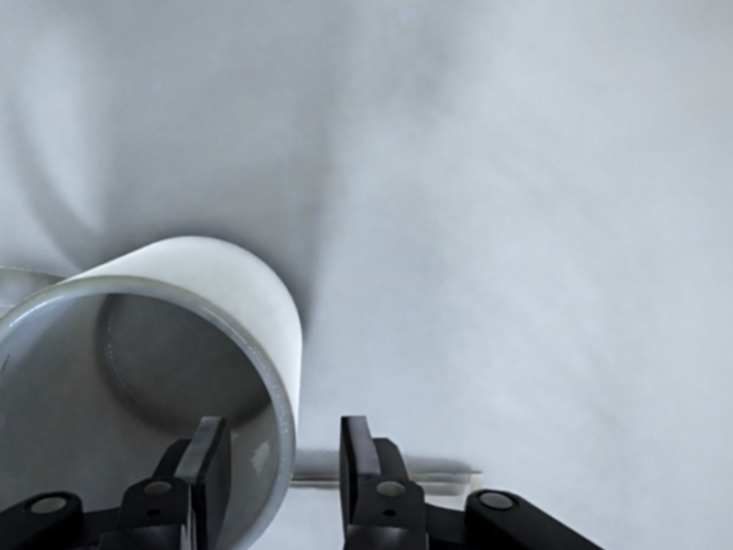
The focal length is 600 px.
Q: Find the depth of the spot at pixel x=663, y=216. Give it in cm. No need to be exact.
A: About 24 centimetres.
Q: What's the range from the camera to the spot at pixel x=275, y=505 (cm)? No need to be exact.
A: About 14 centimetres.
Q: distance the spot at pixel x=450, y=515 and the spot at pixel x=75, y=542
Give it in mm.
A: About 68 millimetres.
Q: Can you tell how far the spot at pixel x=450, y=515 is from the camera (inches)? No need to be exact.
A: About 4 inches.
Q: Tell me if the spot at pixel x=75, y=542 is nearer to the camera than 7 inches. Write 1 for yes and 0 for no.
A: 1
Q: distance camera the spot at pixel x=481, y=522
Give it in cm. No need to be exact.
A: About 10 centimetres.
